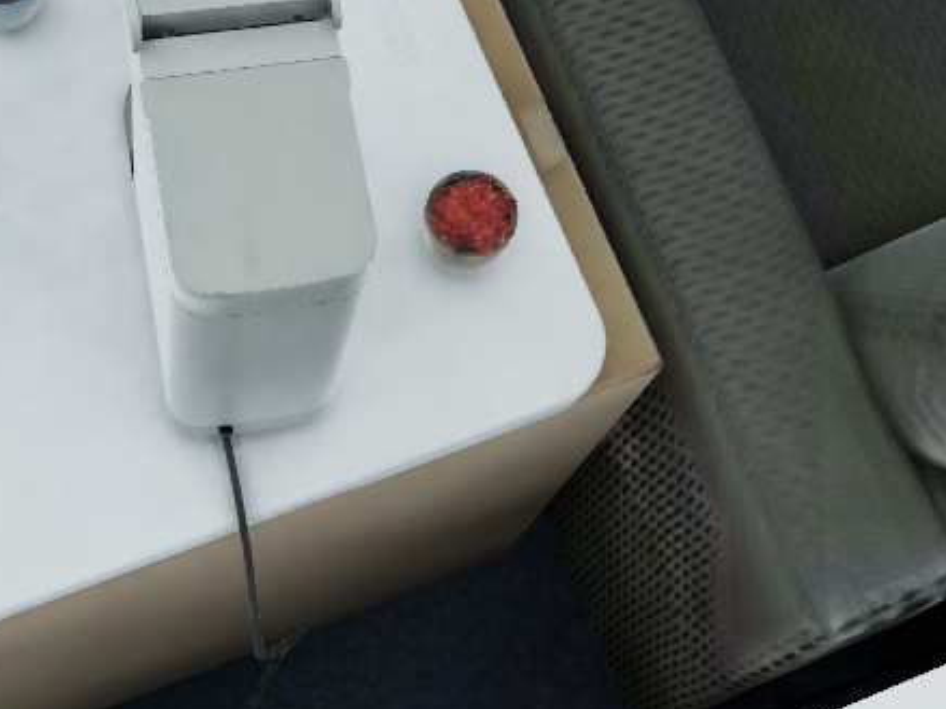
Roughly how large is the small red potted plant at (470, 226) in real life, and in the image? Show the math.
Actual size: about 6.6 cm
Endpoints: (470, 170), (470, 271)
Size in pixels = 271 - 170 = 101 px
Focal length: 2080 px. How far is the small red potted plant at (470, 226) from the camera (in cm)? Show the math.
Distance from the camera = focal length * actual size / size in pixels = 2080 * 6.6 / 101 = 135.9 cm
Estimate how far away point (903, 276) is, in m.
1.462
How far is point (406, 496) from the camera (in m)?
1.500
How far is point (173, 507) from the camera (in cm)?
131.0
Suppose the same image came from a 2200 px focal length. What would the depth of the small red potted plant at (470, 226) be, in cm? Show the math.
Distance from the camera = focal length * actual size / size in pixels = 2200 * 6.6 / 101 = 143.8 cm
